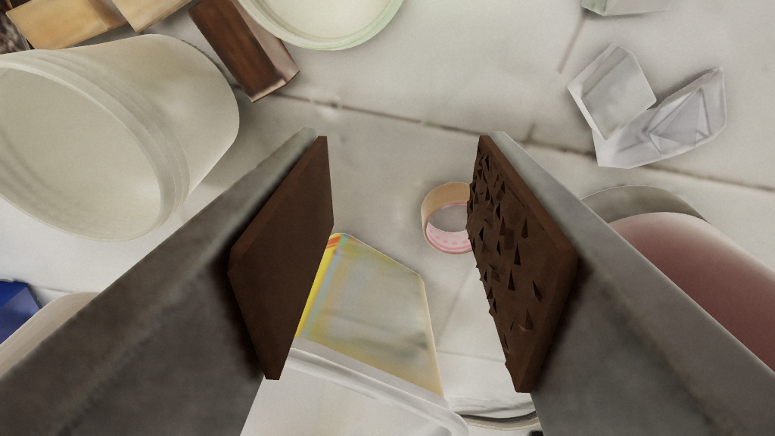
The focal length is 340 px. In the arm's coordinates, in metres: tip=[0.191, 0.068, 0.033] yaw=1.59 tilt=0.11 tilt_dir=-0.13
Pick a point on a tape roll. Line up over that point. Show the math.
Tape roll: at (445, 244)
Spot straight below the gripper: (405, 103)
Gap right in the image ≈ 0.023 m
Gap up in the image ≈ -0.064 m
Image right, in the arm's axes = (cos(yaw), sin(yaw)) = (cos(1.59), sin(1.59)) = (-0.019, 1.000)
Image up, in the arm's axes = (-sin(yaw), cos(yaw)) = (-1.000, -0.019)
Move = gap right × image right + gap up × image up = 0.023 × (-0.019, 1.000) + (-0.064) × (-1.000, -0.019) = (0.064, 0.024) m
Goal = tip + move = (0.191, 0.068) + (0.064, 0.024) = (0.255, 0.092) m
Distance to move = √(0.064² + 0.024²) = 0.068 m
Lined up before moving (within 0.02 m)? 0.068 ≥ 0.02, so no
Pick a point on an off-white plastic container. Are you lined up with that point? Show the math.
Off-white plastic container: at (73, 112)
Spot straight below the gripper: (405, 103)
Gap right in the image ≈ -0.117 m
Gap up in the image ≈ 0.002 m
Image right, in the arm's axes = (cos(yaw), sin(yaw)) = (cos(1.59), sin(1.59)) = (-0.019, 1.000)
Image up, in the arm's axes = (-sin(yaw), cos(yaw)) = (-1.000, -0.019)
Move = gap right × image right + gap up × image up = -0.117 × (-0.019, 1.000) + 0.002 × (-1.000, -0.019) = (0.000, -0.117) m
Goal = tip + move = (0.191, 0.068) + (0.000, -0.117) = (0.191, -0.049) m
Distance to move = √(0.000² + (-0.117)²) = 0.117 m
Lined up (within 0.02 m)? 0.117 ≥ 0.02, so no
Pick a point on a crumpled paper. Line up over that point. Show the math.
Crumpled paper: at (686, 116)
Spot straight below the gripper: (405, 103)
Gap right in the image ≈ 0.108 m
Gap up in the image ≈ -0.001 m
Image right, in the arm's axes = (cos(yaw), sin(yaw)) = (cos(1.59), sin(1.59)) = (-0.019, 1.000)
Image up, in the arm's axes = (-sin(yaw), cos(yaw)) = (-1.000, -0.019)
Move = gap right × image right + gap up × image up = 0.108 × (-0.019, 1.000) + (-0.001) × (-1.000, -0.019) = (-0.001, 0.108) m
Goal = tip + move = (0.191, 0.068) + (-0.001, 0.108) = (0.190, 0.176) m
Distance to move = √((-0.001)² + 0.108²) = 0.108 m
Lined up before moving (within 0.02 m)? 0.108 ≥ 0.02, so no
